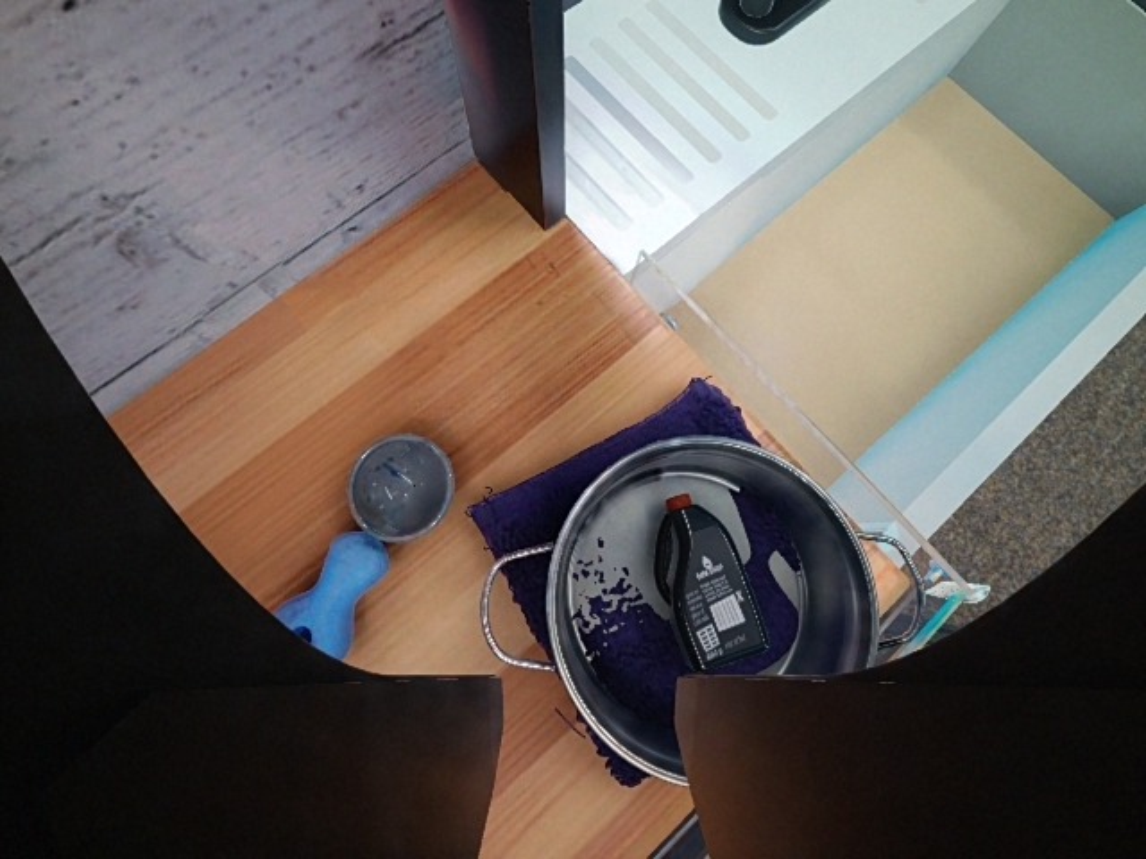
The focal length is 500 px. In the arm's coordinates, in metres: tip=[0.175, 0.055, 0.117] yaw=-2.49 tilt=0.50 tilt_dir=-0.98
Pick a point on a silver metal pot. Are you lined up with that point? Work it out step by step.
Silver metal pot: at (844, 620)
Going straight down, the gripper lands at: (576, 635)
Offset right in the picture ≈ 0.081 m
Offset up in the picture ≈ 0.007 m
Picture right, in the arm's axes = (cos(yaw), sin(yaw)) = (cos(-2.49), sin(-2.49)) = (-0.795, -0.606)
Picture up, in the arm's axes = (-sin(yaw), cos(yaw)) = (0.606, -0.795)
Move = offset right × picture right + offset up × picture up = 0.081 × (-0.795, -0.606) + 0.007 × (0.606, -0.795) = (-0.060, -0.055) m
New position = tip + move = (0.175, 0.055) + (-0.060, -0.055) = (0.115, 0.000) m
Length of the move = √((-0.060)² + (-0.055)²) = 0.081 m
Lined up (within 0.02 m)? 0.081 ≥ 0.02, so no
